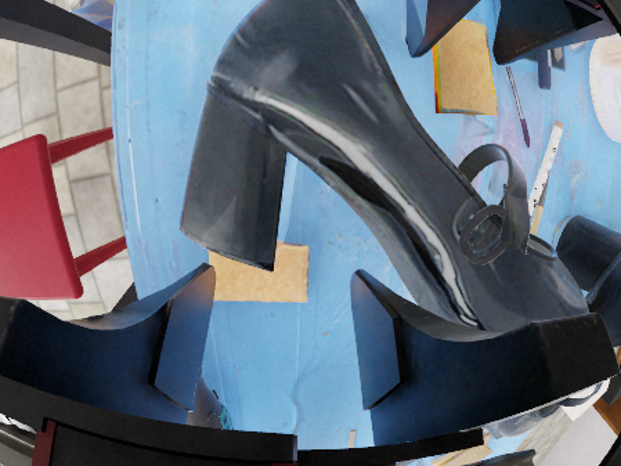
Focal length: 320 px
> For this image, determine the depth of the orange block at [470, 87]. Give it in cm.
14.6 cm.
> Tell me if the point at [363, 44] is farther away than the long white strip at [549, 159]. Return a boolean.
False
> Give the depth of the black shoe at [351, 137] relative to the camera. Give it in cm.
9.2 cm.
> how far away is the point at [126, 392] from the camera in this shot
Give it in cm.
6.1 cm.
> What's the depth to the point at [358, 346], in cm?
13.0 cm.
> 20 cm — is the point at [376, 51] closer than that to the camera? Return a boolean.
True
